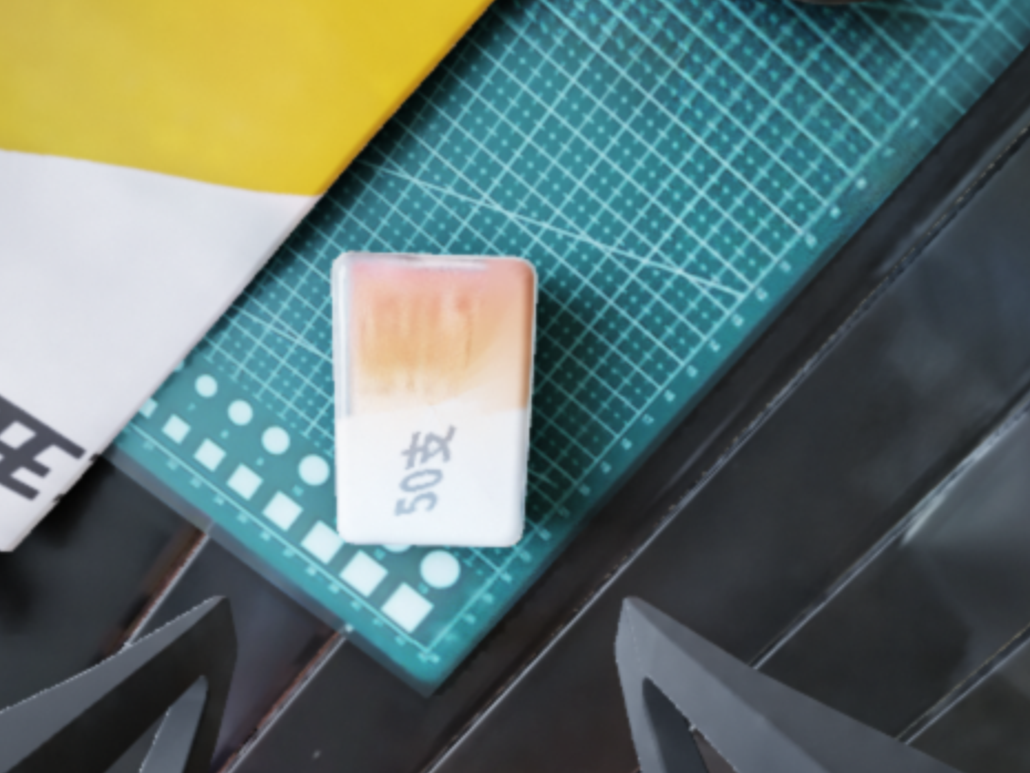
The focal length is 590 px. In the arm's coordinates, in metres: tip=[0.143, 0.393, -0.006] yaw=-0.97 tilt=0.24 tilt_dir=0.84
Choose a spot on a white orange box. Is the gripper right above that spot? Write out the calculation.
White orange box: at (439, 468)
Going straight down, the gripper lands at: (439, 536)
Gap right in the image ≈ 0.000 m
Gap up in the image ≈ 0.019 m
Image right, in the arm's axes = (cos(yaw), sin(yaw)) = (cos(-0.97), sin(-0.97)) = (0.565, -0.825)
Image up, in the arm's axes = (-sin(yaw), cos(yaw)) = (0.825, 0.565)
Move = gap right × image right + gap up × image up = 0.000 × (0.565, -0.825) + 0.019 × (0.825, 0.565) = (0.016, 0.011) m
Goal = tip + move = (0.143, 0.393) + (0.016, 0.011) = (0.159, 0.404) m
Distance to move = √(0.016² + 0.011²) = 0.019 m
Lined up (within 0.02 m)? 0.019 < 0.02, so yes
